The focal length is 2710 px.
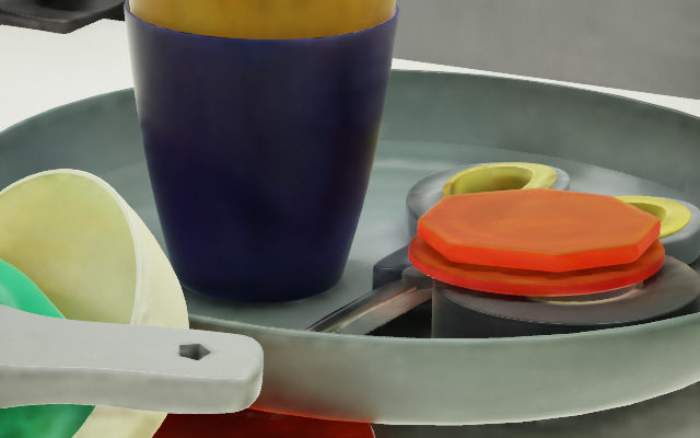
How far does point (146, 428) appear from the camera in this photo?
0.631 m

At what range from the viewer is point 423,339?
65.4 centimetres

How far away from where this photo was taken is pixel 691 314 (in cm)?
67.7

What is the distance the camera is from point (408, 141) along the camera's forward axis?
88.2cm

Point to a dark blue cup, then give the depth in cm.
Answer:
(299, 156), 73.8 cm

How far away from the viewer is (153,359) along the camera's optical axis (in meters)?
0.584

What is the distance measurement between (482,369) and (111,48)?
403 millimetres

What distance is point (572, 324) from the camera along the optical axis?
693 mm

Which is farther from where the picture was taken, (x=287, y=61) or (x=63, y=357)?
(x=287, y=61)

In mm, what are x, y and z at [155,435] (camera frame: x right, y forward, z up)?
(-51, 706, -56)

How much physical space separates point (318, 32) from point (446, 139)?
0.532 feet

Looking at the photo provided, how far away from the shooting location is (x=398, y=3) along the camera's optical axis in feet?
4.947

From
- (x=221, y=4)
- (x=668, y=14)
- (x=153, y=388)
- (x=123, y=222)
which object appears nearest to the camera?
(x=153, y=388)

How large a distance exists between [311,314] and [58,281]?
0.325 ft

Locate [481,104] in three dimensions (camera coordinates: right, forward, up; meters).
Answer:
(0.043, 0.883, 0.037)

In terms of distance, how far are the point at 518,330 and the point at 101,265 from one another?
10.9cm

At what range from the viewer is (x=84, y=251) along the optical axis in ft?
2.204

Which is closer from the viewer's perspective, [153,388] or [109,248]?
[153,388]
